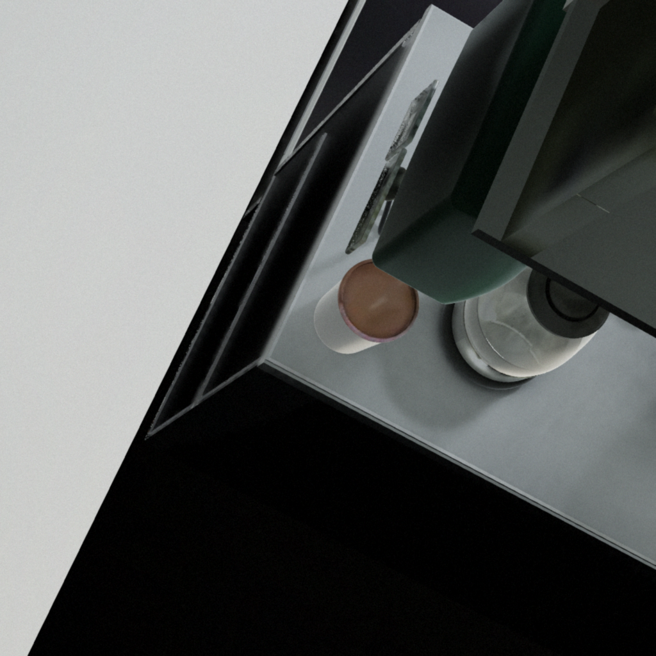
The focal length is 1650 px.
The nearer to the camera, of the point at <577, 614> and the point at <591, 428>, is the point at <591, 428>.
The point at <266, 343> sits 221 centimeters from the camera.
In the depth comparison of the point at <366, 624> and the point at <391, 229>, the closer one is the point at <391, 229>.
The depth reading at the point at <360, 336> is 203 centimeters.
